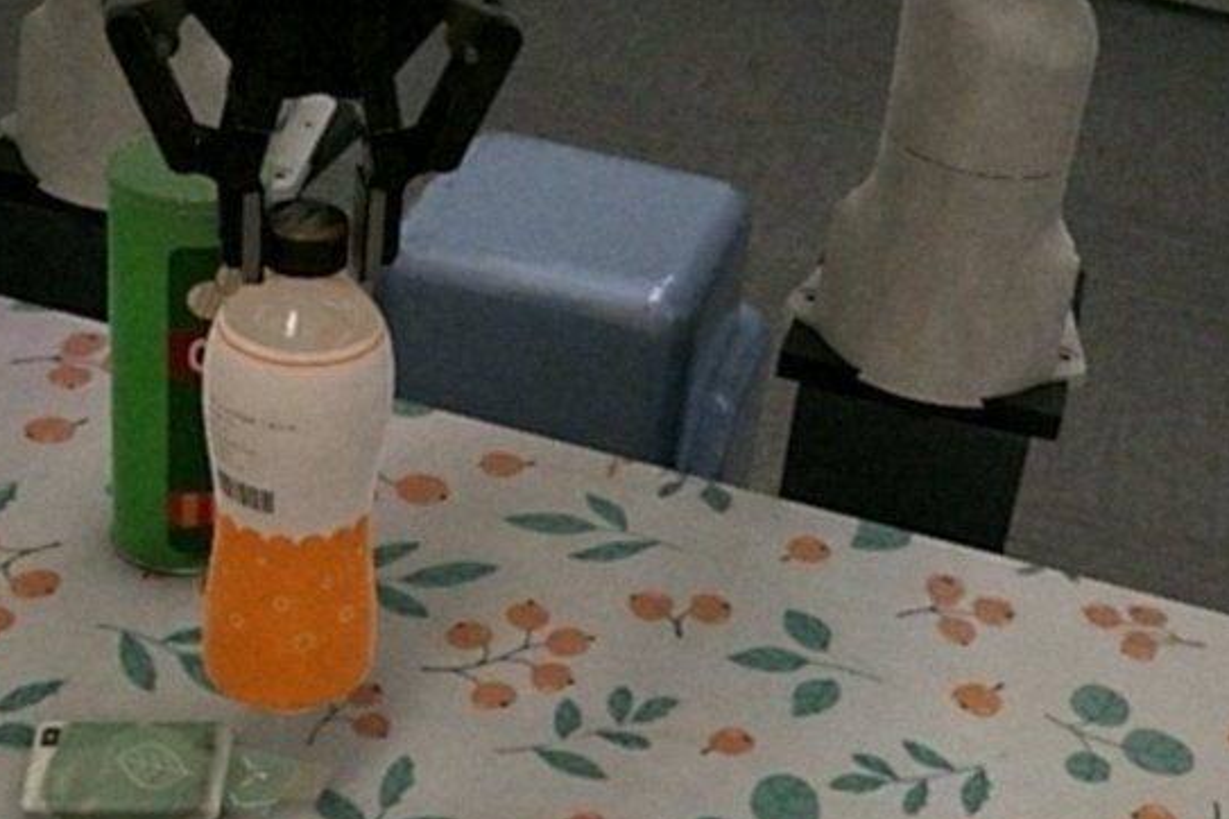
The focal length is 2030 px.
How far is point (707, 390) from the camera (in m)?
1.365
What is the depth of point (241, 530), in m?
0.744
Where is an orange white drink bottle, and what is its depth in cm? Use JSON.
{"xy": [274, 582], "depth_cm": 75.2}
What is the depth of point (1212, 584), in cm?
246.7
